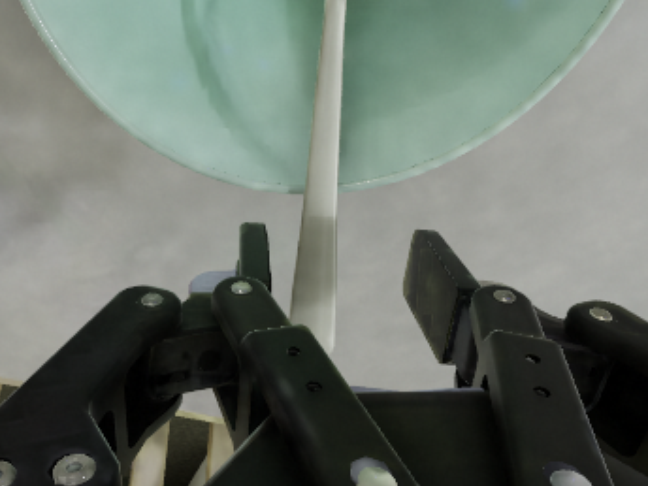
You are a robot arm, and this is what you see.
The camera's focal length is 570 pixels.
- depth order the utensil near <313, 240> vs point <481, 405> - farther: the utensil near <313, 240>
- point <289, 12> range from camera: 7.9 inches
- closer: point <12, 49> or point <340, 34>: point <340, 34>
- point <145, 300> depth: 4.3 inches
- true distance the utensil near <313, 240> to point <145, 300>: 2.7 inches
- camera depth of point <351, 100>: 7.7 inches
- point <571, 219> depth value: 11.6 inches
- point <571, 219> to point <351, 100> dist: 6.0 inches
